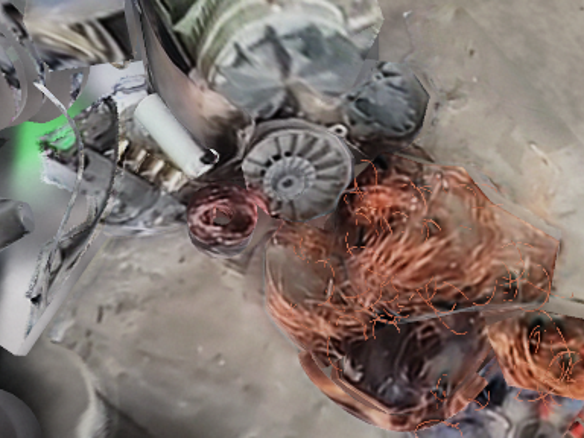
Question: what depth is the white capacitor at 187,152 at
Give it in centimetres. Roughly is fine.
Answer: roughly 38 centimetres

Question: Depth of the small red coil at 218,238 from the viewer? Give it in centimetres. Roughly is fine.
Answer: roughly 34 centimetres

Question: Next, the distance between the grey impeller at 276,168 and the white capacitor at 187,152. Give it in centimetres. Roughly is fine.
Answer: roughly 7 centimetres

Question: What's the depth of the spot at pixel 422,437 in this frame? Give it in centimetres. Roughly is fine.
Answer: roughly 34 centimetres

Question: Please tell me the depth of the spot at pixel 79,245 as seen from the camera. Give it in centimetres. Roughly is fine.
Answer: roughly 35 centimetres

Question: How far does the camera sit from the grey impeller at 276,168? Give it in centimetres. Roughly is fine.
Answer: roughly 36 centimetres

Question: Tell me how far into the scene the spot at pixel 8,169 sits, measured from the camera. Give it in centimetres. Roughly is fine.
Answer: roughly 36 centimetres

